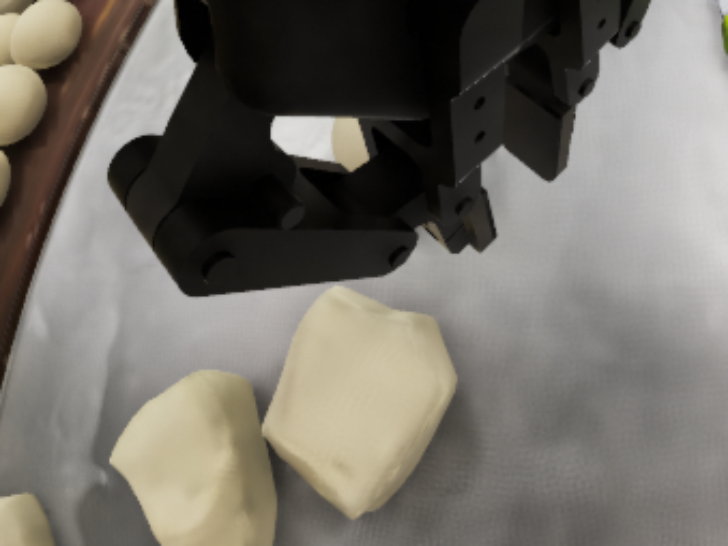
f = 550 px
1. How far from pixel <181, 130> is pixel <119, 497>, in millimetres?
222
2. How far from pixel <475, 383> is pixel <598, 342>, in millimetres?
48
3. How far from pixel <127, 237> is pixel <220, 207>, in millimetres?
218
